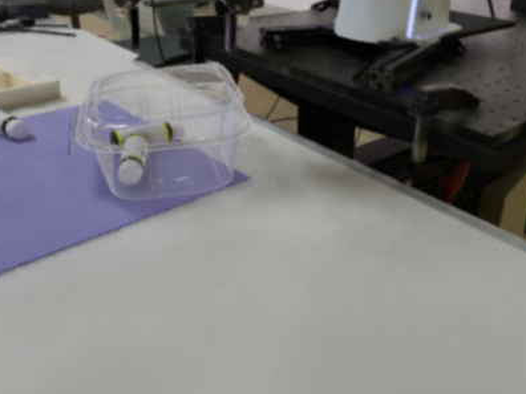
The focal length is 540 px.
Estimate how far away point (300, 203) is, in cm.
51.4
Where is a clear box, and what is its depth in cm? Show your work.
Position in the image: (211, 88)
Opposite edges: (67, 142), (252, 122)
Span in pixels = √((252 − 67)² + (142 − 122)²) = 186 px
True span ≈ 17.2 cm
Distance = focal length × true span / span in pixels = 540 × 17.2 / 186 = 49.9 cm
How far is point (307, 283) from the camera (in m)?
0.404
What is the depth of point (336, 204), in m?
0.515
